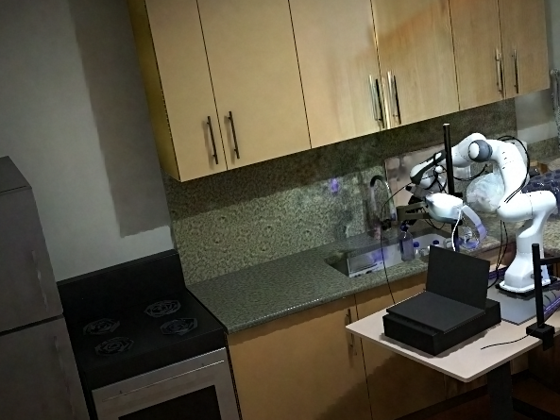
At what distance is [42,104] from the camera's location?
155.96 inches

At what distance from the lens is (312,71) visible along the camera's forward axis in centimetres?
408.2

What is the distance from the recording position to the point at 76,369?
138.36 inches

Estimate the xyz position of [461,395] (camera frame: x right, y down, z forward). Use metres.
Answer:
(0.918, 0.941, 4.578)

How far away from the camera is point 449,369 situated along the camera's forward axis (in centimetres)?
337.0

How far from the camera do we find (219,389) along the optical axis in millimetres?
3911

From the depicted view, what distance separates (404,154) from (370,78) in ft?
2.034

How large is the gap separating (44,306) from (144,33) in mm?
1239

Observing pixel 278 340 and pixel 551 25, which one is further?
pixel 551 25

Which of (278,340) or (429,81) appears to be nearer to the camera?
(278,340)

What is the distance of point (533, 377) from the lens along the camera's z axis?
471.3cm

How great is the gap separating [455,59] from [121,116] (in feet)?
5.298

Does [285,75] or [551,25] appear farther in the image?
[551,25]

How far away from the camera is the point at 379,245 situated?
4.561 m

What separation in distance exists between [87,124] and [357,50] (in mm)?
1270

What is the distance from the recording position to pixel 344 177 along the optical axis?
15.114 feet

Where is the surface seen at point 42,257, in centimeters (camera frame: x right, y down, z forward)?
(-88.6, 17.6, 336.6)
